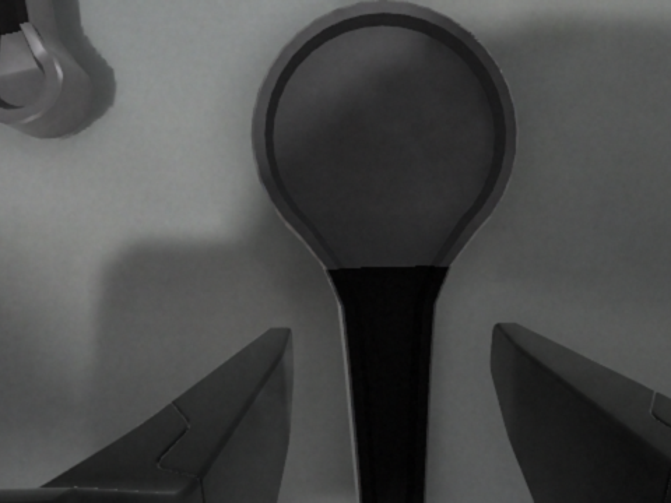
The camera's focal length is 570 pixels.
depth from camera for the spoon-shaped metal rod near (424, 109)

11.9 cm.

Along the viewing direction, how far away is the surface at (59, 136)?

12.8 cm.

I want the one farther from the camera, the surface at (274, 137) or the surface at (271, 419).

The surface at (274, 137).

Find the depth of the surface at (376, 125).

11.9 cm.

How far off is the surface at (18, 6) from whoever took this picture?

11.6 cm.

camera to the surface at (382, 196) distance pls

11.9 cm.

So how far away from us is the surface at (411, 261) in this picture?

12.0 cm.

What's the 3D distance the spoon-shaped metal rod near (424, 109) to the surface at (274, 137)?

3.2 cm.

